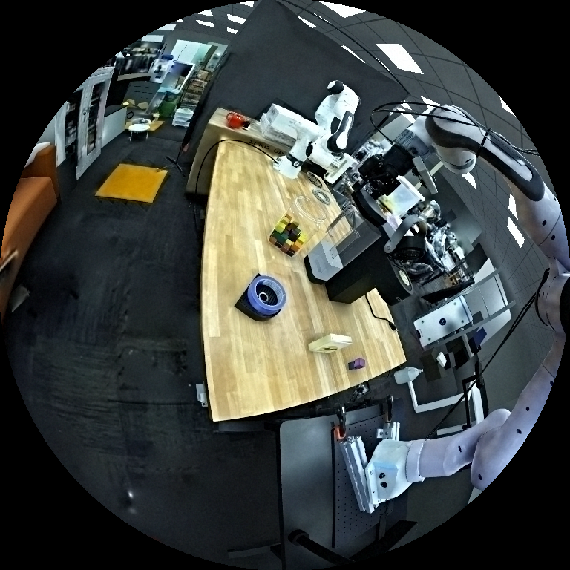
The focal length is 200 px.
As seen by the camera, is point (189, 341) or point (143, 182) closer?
point (189, 341)

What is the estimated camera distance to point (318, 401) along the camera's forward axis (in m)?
1.259

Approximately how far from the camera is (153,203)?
1.349m

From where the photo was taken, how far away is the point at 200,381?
95.0 cm

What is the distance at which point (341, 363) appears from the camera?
23.03 inches

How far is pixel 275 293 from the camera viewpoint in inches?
21.69

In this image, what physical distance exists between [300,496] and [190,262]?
4.670ft

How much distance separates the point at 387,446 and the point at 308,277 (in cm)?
61.6

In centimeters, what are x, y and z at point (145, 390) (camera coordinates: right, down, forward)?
(-73.8, 55.8, 75.0)

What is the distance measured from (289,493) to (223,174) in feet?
3.815

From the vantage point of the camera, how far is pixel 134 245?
1.102 meters

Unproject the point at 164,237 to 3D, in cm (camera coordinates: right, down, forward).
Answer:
(-91.6, -36.3, 127.4)

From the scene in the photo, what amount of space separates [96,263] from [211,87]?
1812 millimetres

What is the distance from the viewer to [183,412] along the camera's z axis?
80.5 centimetres

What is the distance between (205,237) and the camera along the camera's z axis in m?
0.559

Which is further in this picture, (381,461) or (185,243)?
(185,243)

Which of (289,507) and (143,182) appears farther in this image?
(143,182)
